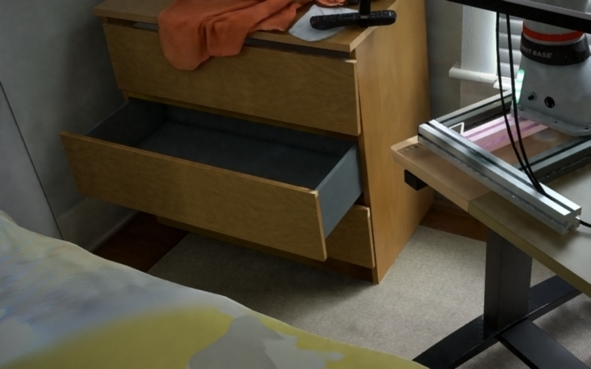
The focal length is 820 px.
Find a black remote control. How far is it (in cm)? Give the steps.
Location: (325, 24)
Opposite edges: (309, 23), (358, 19)
Size in pixels = sqrt((358 - 309)**2 + (23 - 19)**2) = 49 px
Actual size ~ 12.1 cm
Depth = focal length * actual size / size in pixels = 820 * 12.1 / 49 = 202.5 cm
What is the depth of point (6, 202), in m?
2.18
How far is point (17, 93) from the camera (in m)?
2.26
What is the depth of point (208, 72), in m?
2.24
